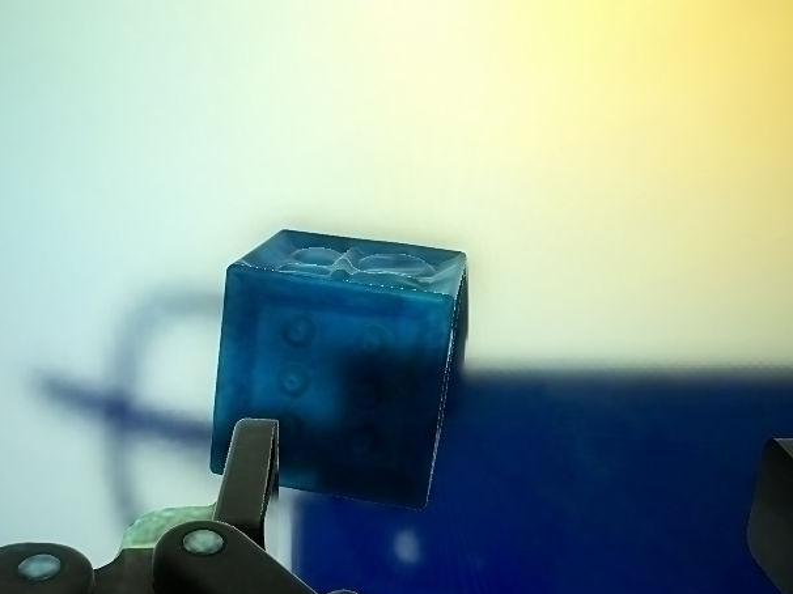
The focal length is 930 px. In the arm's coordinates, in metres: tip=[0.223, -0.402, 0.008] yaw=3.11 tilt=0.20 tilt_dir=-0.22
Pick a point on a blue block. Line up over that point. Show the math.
Blue block: at (350, 415)
Spot straight below the gripper: (508, 318)
Offset right in the picture ≈ -0.037 m
Offset up in the picture ≈ -0.014 m
Picture right, in the arm's axes = (cos(yaw), sin(yaw)) = (cos(3.11), sin(3.11)) = (-1.000, 0.032)
Picture up, in the arm's axes = (-sin(yaw), cos(yaw)) = (-0.032, -1.000)
Move = offset right × picture right + offset up × picture up = -0.037 × (-1.000, 0.032) + (-0.014) × (-0.032, -1.000) = (0.037, 0.013) m
Goal = tip + move = (0.223, -0.402) + (0.037, 0.013) = (0.260, -0.389) m
Length of the move = √(0.037² + 0.013²) = 0.039 m
Already lined up (within 0.02 m)? 0.039 ≥ 0.02, so no
